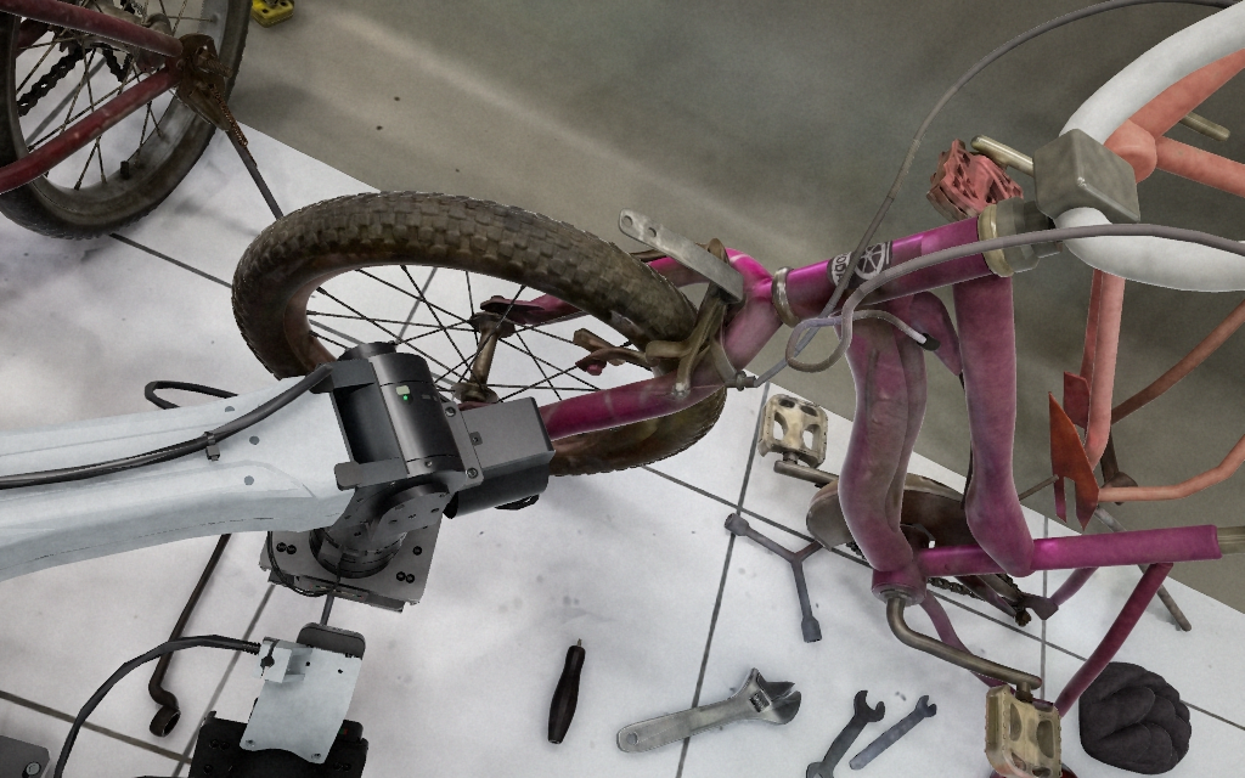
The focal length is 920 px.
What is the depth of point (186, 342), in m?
0.87
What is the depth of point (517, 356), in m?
0.99
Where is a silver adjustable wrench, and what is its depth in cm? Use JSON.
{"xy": [777, 715], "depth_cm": 89.7}
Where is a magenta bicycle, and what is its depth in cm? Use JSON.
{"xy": [865, 508], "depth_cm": 78.2}
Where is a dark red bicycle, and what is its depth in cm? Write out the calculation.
Position in the image: (213, 77)
Edge pixels: (142, 6), (142, 217)
Apparent span = 217 − 6 = 211 px
Actual span ≈ 19.6 cm
Depth = focal length × actual span ÷ apparent span = 920 × 19.6 ÷ 211 = 85.5 cm
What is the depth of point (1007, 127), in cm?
105.5
